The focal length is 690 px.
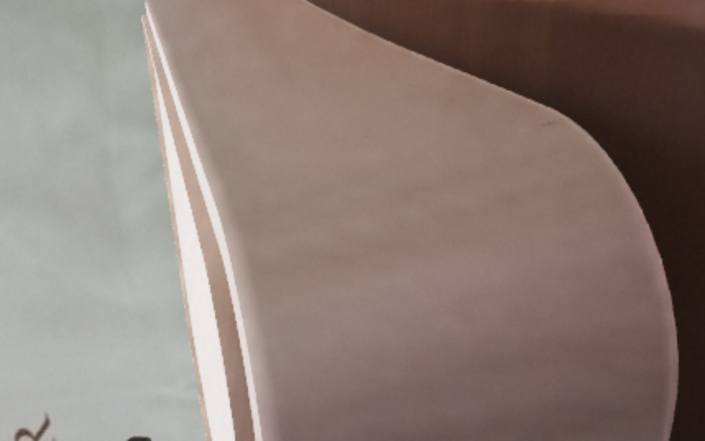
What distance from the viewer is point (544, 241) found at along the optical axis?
0.231 ft

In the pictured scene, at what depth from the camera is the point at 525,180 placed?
0.243ft

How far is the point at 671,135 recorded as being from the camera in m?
0.102

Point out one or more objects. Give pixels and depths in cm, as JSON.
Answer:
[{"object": "long tray", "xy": [331, 272], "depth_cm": 6.9}]

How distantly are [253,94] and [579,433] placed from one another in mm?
72

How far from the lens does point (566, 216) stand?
7.1 cm

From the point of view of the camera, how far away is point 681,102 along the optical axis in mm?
99

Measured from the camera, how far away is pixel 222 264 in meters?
0.077

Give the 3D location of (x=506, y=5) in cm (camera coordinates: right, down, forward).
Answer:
(2.9, -4.1, 13.1)

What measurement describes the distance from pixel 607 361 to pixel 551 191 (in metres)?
0.018

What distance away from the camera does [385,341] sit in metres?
0.067

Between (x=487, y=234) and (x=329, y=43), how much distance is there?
82 millimetres

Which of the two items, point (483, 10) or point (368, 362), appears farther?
point (483, 10)

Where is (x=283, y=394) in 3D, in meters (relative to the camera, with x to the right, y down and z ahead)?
(-0.006, 0.016, 0.066)

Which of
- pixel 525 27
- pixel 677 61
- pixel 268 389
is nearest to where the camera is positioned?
pixel 268 389

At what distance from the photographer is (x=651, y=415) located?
0.072 meters

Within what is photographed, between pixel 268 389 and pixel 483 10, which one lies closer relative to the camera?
pixel 268 389

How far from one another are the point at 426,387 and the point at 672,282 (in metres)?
0.059
